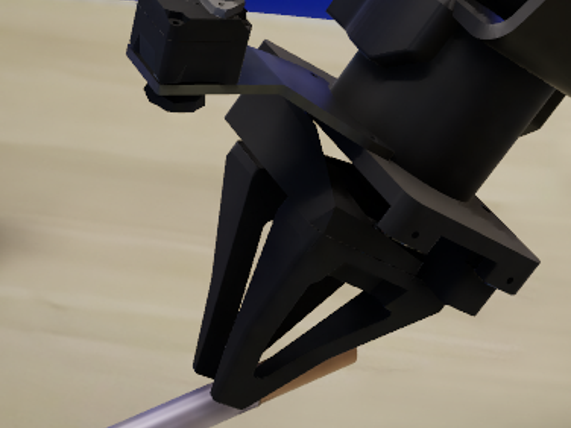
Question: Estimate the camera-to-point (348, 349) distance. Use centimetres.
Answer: Estimated at 50.8 cm.

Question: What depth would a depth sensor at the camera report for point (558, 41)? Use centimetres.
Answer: Around 44.6 cm.

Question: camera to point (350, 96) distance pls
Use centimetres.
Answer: The camera is 47.3 cm from point (350, 96).

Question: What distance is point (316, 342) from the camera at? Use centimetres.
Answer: It's about 50.5 cm away.

